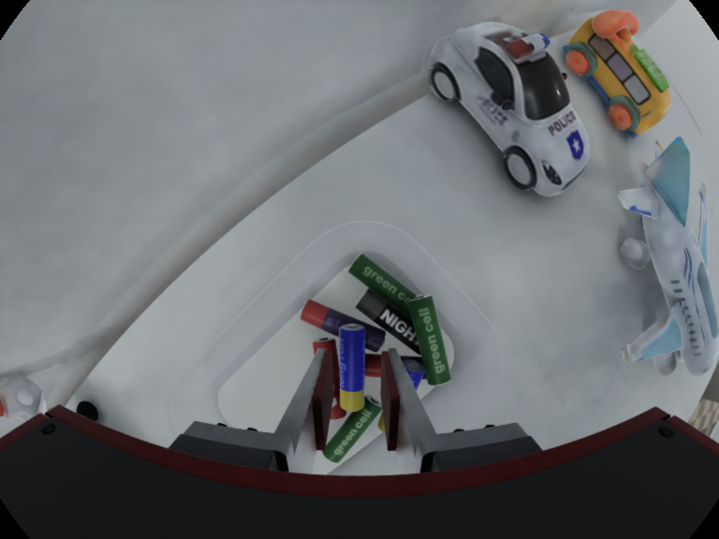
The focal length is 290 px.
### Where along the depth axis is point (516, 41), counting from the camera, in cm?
11.6

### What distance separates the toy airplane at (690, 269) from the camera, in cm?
11.9

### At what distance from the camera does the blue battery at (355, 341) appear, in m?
0.147

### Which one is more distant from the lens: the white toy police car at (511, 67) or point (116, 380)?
point (116, 380)

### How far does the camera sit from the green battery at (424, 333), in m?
0.148

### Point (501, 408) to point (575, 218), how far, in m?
0.152

